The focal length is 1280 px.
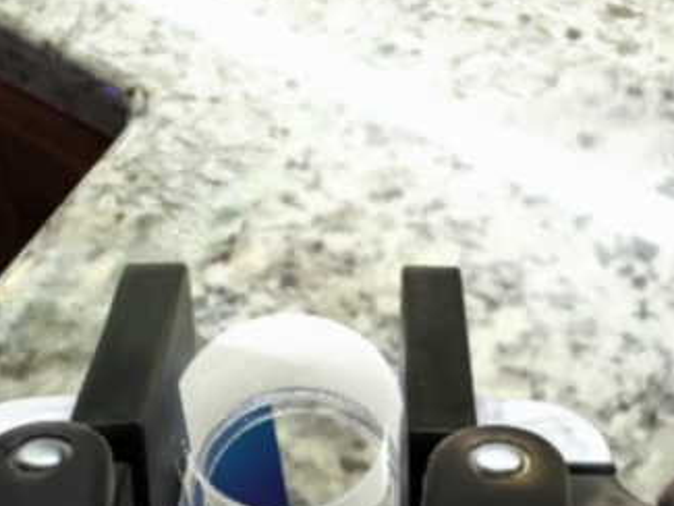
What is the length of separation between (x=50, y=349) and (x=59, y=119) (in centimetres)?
17.9

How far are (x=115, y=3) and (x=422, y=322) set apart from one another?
30.8 centimetres

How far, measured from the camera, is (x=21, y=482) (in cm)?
10.5

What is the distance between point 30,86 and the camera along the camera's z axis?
1.411ft

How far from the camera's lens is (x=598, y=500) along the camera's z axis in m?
0.11

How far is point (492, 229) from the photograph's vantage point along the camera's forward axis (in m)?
0.37

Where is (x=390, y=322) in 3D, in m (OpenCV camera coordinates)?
(0.015, 0.019, 0.355)

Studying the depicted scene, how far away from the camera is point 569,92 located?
398 millimetres

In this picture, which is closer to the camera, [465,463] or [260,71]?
[465,463]

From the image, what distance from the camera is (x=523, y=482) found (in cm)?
10.5

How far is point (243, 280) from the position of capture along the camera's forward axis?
36.2 centimetres

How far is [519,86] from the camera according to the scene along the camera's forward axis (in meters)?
0.40

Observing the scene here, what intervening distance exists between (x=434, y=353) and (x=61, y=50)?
12.01 inches

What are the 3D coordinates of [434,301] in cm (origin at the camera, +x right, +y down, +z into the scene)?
(1.1, 0.5, 14.0)

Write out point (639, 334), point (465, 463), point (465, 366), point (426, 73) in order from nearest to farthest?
point (465, 463) < point (465, 366) < point (639, 334) < point (426, 73)

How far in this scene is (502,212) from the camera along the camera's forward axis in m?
0.37

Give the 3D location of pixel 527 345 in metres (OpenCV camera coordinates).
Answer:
(0.052, 0.025, 0.351)

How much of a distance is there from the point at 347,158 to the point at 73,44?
98mm

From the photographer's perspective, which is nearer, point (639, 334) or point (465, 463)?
point (465, 463)

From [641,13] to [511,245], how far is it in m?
0.10

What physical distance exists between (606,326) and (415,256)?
0.187 ft

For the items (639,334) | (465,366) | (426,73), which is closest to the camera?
(465,366)

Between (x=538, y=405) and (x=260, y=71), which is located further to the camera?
(x=260, y=71)
